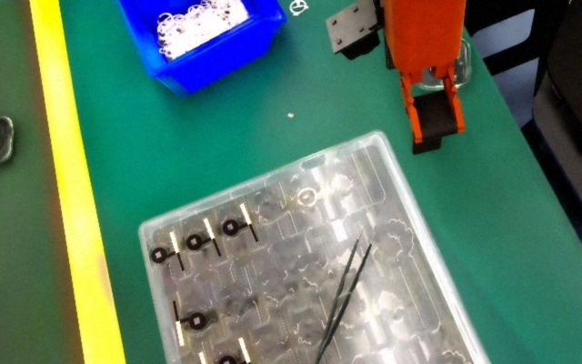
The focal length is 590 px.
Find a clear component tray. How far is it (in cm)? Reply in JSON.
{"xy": [277, 271], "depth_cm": 46.8}
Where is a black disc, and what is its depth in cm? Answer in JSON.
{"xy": [230, 228], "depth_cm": 49.2}
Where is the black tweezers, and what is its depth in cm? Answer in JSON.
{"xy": [328, 339], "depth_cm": 43.4}
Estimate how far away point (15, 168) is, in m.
0.576
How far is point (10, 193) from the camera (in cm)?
56.7
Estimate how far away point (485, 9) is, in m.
0.986
